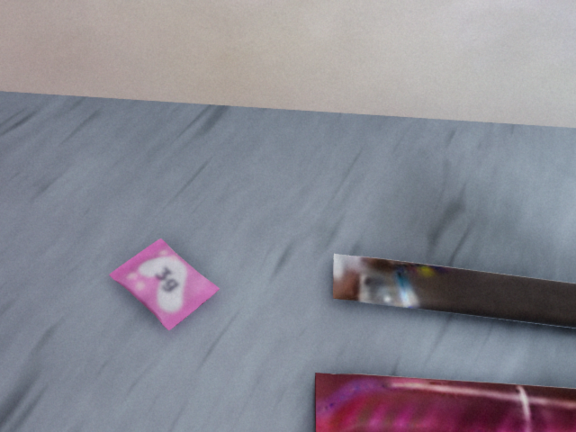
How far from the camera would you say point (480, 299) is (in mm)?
236

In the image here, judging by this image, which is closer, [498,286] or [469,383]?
[469,383]

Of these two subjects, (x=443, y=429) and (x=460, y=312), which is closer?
(x=443, y=429)

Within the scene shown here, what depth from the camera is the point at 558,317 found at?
0.236m

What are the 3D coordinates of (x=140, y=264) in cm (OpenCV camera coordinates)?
(-5.8, 1.9, 23.4)

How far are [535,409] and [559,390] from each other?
15mm

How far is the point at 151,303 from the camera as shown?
22.2 cm

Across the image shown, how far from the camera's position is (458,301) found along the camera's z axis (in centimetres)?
23.4

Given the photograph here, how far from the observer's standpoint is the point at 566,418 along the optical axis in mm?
204

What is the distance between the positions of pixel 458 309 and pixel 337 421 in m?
0.071

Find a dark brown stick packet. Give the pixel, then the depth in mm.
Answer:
(552, 303), 238 mm

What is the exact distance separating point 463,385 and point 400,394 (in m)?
0.025

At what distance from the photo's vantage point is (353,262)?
9.58 inches

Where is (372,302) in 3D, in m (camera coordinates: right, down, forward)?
(0.034, 0.035, 0.235)

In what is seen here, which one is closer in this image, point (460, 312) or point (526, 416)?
point (526, 416)

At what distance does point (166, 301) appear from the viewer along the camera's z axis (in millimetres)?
223

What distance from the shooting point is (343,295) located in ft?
0.768

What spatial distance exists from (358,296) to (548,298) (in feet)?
0.263

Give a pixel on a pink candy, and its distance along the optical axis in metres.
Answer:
(164,275), 0.229 metres
